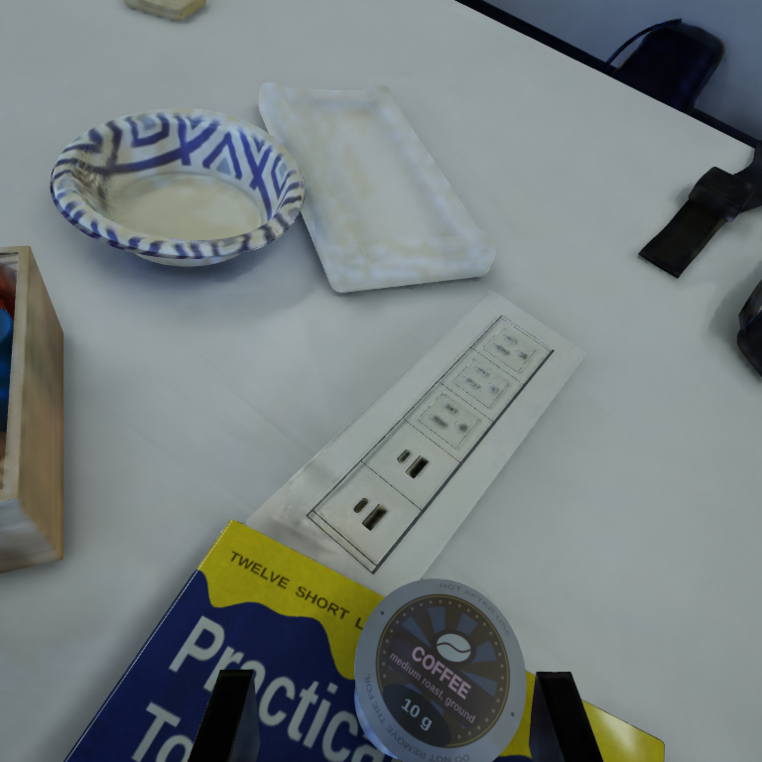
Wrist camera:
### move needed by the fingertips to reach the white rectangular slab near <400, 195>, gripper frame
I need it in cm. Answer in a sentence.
The three-part move needed to put the fingertips on the white rectangular slab is 1.2 centimetres right, 10.6 centimetres up and 34.0 centimetres forward.

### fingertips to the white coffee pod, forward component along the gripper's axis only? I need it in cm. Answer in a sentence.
Depth-wise, along the approach, the white coffee pod lies in front of the fingers by 2.9 centimetres.

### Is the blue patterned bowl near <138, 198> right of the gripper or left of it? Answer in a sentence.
To grasp the blue patterned bowl near <138, 198>, the jaws have to slide left.

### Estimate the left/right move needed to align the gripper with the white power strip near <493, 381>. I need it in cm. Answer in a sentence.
The lateral offset of the white power strip from the gripper fingertips is 6.7 centimetres right.

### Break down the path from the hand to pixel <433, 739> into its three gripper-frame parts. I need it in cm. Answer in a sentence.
The fingertips will meet pixel <433, 739> after a gripper-frame move of 1.1 centimetres right, 3.4 centimetres down and 1.4 centimetres forward.

